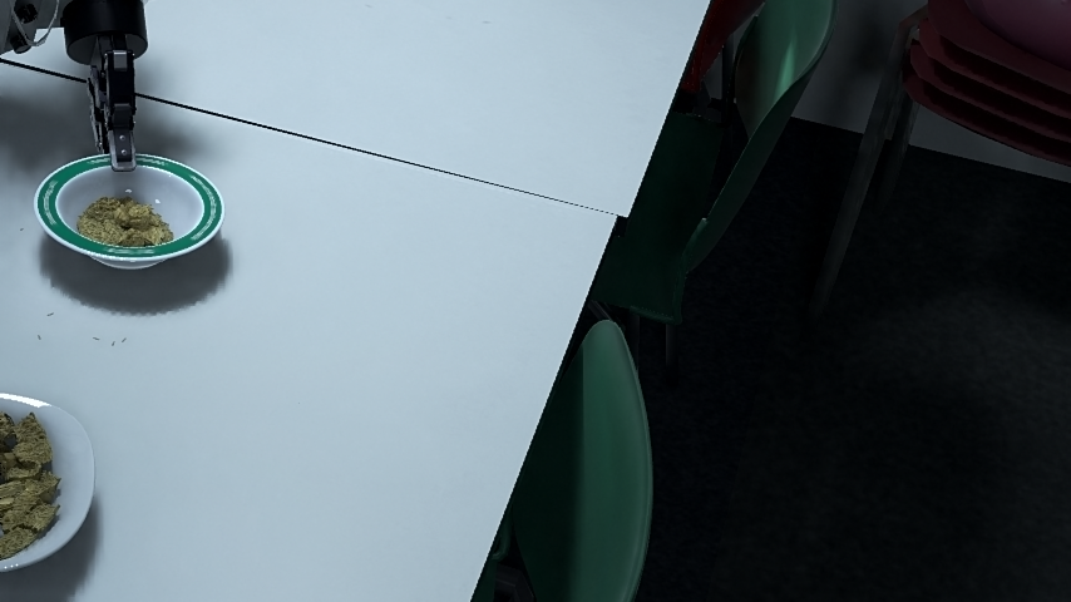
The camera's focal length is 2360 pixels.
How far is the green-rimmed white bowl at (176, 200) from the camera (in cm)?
206.3
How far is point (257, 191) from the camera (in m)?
2.24
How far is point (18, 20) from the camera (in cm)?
208.4
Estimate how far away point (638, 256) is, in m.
2.77
